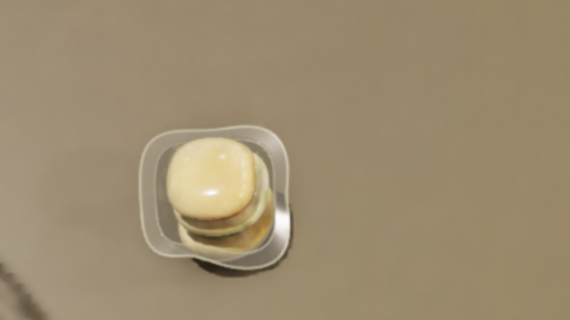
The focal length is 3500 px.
distance camera to point <411, 285> = 90.8 cm
measured depth of point <391, 185> = 91.7 cm
real distance point <391, 185> to point <490, 214> = 2.7 cm
point <133, 266> depth estimate = 90.9 cm
point <371, 118> z distance from camera = 92.3 cm
